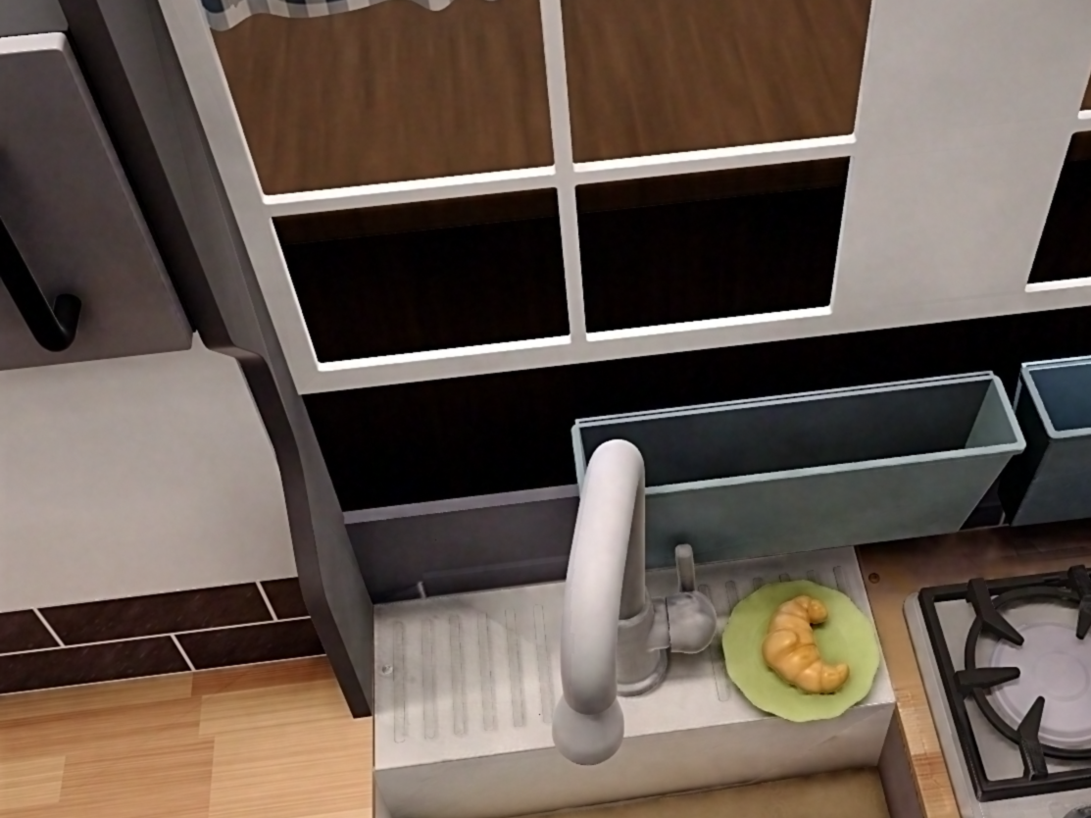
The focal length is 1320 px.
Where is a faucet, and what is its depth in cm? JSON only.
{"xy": [612, 474], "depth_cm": 61.8}
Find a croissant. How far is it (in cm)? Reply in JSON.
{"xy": [805, 660], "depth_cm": 79.8}
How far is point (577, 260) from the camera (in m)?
0.638
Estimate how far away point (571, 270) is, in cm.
64.3
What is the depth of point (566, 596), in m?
0.590
